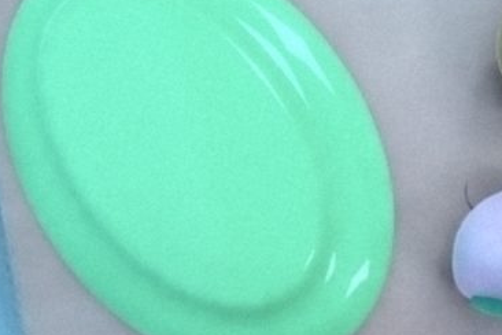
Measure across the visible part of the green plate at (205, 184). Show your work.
True span ≈ 16.0 cm
Edge pixels: (56, 248), (340, 59)
Span in pixels = √((340 − 56)² + (248 − 59)²) = 341 px
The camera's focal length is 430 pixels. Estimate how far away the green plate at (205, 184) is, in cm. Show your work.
Distance from the camera = focal length × true span / span in pixels = 430 × 16.0 / 341 = 20.2 cm
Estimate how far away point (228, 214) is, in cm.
18.5
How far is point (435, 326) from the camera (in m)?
0.19
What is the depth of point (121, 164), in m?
0.19
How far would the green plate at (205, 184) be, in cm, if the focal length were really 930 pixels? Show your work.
Distance from the camera = focal length × true span / span in pixels = 930 × 16.0 / 341 = 43.6 cm
